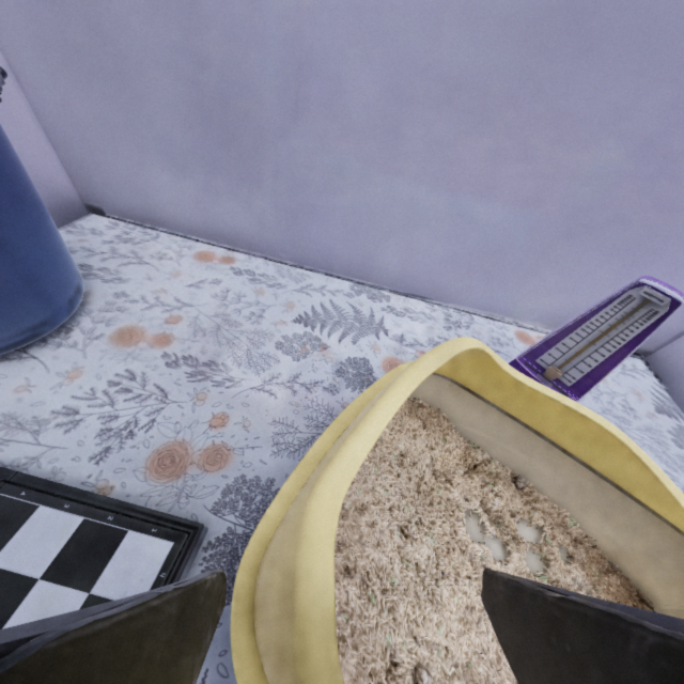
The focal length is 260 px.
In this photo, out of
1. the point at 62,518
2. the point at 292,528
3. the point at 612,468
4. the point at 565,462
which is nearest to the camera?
the point at 292,528

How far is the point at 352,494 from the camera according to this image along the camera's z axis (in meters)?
0.227

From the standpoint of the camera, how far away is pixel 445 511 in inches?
10.33

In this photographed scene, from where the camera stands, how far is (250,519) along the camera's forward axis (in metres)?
0.237

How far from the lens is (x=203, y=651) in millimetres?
74

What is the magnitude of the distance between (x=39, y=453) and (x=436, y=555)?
37.3 cm

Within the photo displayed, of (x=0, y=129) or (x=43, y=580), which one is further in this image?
(x=0, y=129)

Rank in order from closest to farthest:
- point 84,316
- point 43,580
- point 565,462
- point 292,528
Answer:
point 292,528
point 43,580
point 565,462
point 84,316

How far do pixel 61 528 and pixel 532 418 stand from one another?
1.307 ft

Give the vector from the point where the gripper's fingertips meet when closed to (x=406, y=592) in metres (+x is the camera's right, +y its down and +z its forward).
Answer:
(0.048, 0.128, 0.122)

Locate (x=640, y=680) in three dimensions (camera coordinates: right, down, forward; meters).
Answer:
(0.047, 0.054, 0.041)

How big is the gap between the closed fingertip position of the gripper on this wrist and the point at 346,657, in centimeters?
16.4

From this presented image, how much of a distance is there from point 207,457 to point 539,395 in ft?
1.014

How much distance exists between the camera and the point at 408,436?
282 millimetres

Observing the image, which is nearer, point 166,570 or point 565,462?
point 166,570

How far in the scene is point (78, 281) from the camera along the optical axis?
0.335 meters

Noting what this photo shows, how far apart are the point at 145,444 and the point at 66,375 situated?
13.1 cm

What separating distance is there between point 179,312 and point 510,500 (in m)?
0.478

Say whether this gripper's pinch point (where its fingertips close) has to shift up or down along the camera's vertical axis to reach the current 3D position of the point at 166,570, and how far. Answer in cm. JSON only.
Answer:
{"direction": "down", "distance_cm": 9.5}

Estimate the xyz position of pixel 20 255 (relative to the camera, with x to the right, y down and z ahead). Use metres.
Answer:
(-0.313, -0.084, 0.254)

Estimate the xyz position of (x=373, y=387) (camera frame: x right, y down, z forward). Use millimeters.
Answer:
(30, 44, 251)

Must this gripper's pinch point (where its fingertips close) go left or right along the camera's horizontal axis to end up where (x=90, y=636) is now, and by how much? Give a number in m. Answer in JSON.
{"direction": "left", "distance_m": 0.043}

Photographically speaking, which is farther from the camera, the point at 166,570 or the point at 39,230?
the point at 39,230

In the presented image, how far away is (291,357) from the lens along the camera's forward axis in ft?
1.190

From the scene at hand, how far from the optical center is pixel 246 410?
0.990 ft

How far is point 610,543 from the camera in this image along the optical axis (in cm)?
25.6

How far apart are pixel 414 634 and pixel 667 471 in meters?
0.424
